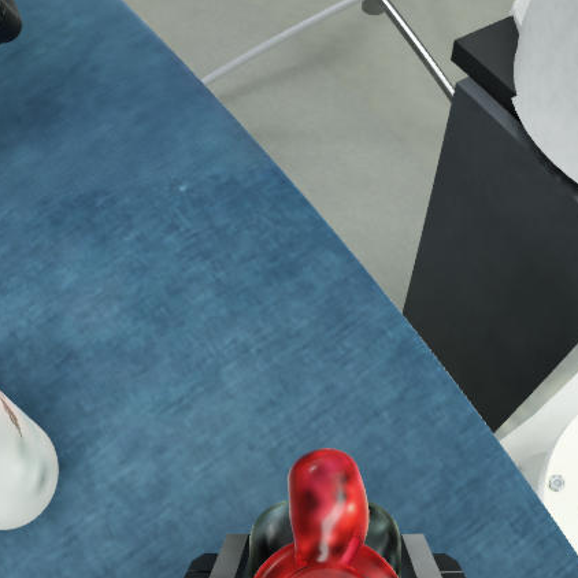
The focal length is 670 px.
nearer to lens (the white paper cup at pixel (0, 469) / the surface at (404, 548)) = surface at (404, 548)
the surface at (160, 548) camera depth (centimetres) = 25
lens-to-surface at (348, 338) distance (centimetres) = 29
